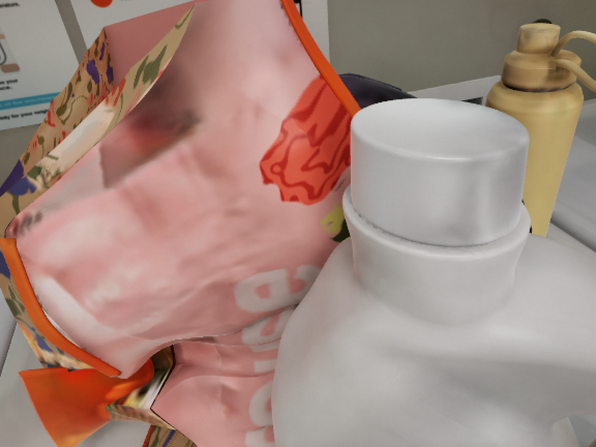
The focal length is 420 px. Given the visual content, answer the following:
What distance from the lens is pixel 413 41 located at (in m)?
0.847

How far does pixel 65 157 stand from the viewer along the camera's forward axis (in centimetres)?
21.6

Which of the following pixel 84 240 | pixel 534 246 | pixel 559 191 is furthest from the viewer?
pixel 559 191

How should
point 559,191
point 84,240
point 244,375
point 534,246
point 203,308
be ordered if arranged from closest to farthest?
point 534,246
point 84,240
point 203,308
point 244,375
point 559,191

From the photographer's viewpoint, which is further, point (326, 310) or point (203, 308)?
point (203, 308)

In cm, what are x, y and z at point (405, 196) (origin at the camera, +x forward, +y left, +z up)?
(11.6, -3.0, 0.8)

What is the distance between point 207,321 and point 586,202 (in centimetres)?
59.8

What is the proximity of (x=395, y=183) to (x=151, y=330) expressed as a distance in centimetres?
15.6

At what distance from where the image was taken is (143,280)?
0.198m

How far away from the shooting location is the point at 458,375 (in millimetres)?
140

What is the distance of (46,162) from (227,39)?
118 mm

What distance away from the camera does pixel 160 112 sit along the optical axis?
0.594ft

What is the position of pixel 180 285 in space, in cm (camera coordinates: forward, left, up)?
(20.4, 5.6, -3.0)

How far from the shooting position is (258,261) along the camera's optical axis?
206mm

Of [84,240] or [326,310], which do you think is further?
[84,240]

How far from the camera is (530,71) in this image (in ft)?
1.258

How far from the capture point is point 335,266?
176mm

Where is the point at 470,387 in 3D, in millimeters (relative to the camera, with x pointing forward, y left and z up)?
(143, -60, -57)

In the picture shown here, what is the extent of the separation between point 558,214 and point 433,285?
551 millimetres

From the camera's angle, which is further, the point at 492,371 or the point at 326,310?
the point at 326,310

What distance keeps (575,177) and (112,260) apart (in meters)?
0.699

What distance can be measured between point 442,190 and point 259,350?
0.198 m

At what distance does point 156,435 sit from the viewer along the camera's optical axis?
0.366 m
